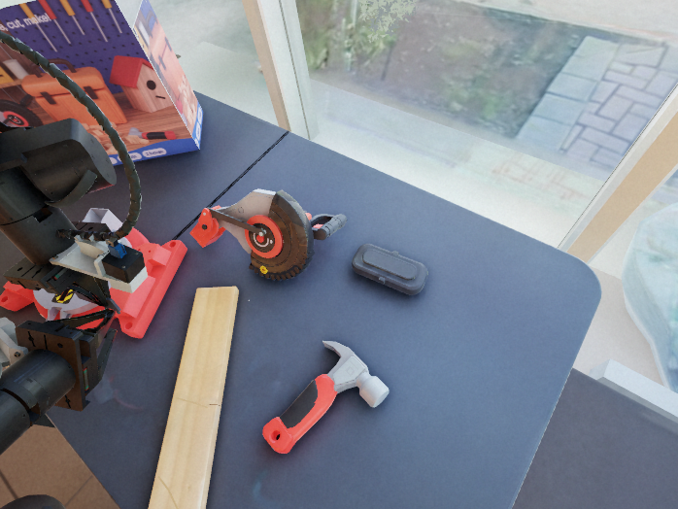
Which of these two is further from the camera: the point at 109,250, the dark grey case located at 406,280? The dark grey case located at 406,280
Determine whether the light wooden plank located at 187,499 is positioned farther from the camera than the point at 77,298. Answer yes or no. No
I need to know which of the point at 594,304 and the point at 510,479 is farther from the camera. The point at 594,304
